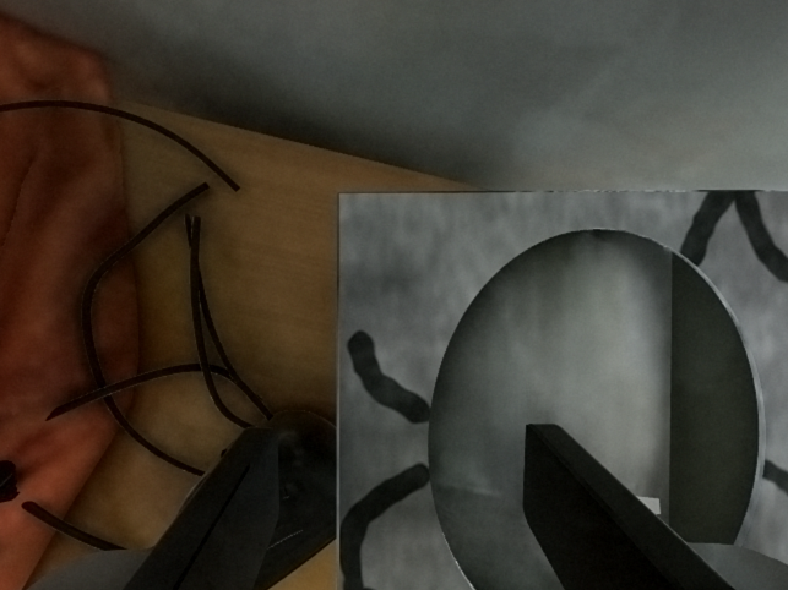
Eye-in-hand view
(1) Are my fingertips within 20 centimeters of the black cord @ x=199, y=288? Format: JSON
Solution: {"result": true}
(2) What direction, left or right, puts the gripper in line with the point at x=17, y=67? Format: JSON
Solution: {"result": "left"}
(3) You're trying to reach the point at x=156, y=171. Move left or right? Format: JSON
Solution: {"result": "left"}
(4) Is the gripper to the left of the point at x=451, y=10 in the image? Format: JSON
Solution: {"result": true}
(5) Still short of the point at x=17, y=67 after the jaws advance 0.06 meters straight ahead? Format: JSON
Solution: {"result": true}
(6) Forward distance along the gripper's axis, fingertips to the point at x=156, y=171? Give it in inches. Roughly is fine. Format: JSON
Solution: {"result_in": 5}
